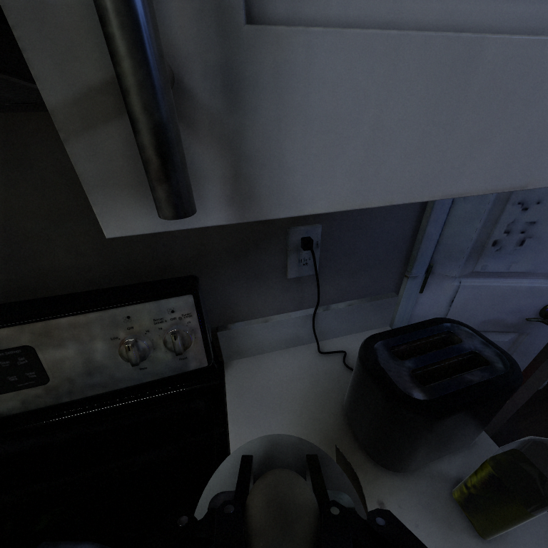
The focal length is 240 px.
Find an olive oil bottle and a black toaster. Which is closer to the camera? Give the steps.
Olive oil bottle: at (515, 489), depth ≈ 28.0 cm
Black toaster: at (404, 419), depth ≈ 32.9 cm
Depths: 28.0 < 32.9
Closer to the camera: olive oil bottle
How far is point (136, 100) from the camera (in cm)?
5.4
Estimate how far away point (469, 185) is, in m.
0.130
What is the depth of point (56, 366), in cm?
37.9
